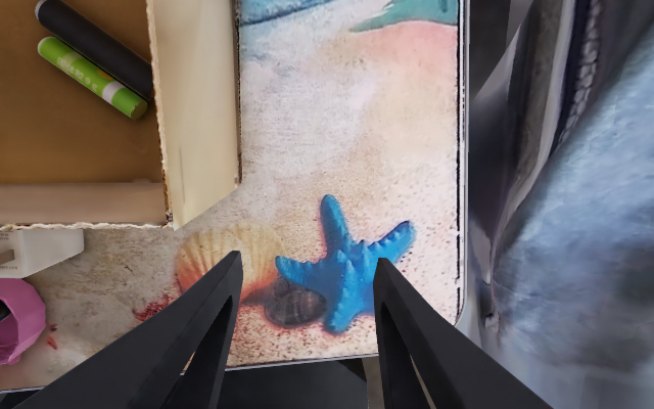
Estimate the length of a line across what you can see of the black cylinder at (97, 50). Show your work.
True size ≈ 2.0 cm
Opposite edges: (90, 60), (109, 33)
Apparent size = √((109 − 90)² + (60 − 33)²) = 33 px
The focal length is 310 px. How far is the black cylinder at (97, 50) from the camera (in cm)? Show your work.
Distance from the camera = focal length × true size / apparent size = 310 × 2.0 / 33 = 18.8 cm
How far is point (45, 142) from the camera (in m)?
0.213
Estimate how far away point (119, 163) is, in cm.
21.8
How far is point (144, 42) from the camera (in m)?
0.205
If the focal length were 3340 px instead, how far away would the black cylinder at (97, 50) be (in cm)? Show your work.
Distance from the camera = focal length × true size / apparent size = 3340 × 2.0 / 33 = 202.4 cm
